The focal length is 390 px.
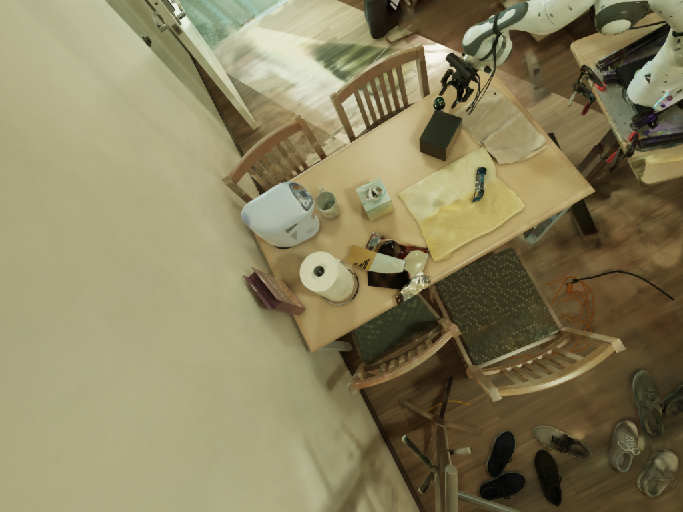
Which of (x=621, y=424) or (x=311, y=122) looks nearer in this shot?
(x=621, y=424)

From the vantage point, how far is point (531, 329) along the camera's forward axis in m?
1.76

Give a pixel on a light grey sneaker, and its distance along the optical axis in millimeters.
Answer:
[621, 442], 1889 millimeters

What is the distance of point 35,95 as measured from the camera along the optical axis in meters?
0.87

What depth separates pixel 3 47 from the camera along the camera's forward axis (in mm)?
863

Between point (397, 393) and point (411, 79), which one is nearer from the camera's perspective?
point (397, 393)

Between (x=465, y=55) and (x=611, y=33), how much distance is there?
0.52 metres

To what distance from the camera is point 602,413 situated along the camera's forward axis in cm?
199.8

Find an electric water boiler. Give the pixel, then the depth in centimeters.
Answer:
(280, 229), 154.6 centimeters

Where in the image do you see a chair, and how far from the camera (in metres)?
(494, 322), 1.801 metres

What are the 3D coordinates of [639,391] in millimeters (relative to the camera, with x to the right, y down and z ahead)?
(1485, 673, 1947)

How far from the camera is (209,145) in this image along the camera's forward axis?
208.3 centimetres

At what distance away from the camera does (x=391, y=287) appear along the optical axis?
5.279 feet

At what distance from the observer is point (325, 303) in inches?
65.62

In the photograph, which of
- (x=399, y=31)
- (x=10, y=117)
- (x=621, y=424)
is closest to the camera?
(x=10, y=117)

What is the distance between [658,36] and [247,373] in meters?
1.97

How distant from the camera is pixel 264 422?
1.02 meters

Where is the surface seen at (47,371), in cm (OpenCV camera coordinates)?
(-41.0, 16.1, 54.3)

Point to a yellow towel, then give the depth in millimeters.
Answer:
(451,197), 1634 millimeters

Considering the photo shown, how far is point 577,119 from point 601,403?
1.64 m

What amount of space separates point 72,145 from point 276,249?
3.155 ft
